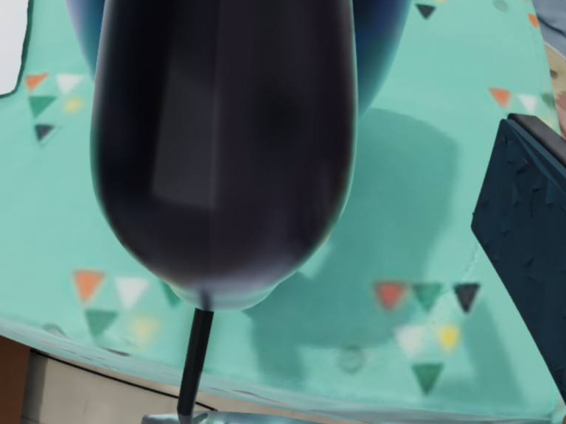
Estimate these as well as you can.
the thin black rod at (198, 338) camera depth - 0.216 m
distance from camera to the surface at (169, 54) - 0.062 m
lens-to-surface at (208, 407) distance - 0.938 m
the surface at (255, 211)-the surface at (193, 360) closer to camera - The surface at (255, 211)
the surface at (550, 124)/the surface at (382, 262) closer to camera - The surface at (382, 262)
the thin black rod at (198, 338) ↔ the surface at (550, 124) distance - 0.266 m
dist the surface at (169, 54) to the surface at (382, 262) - 0.202 m
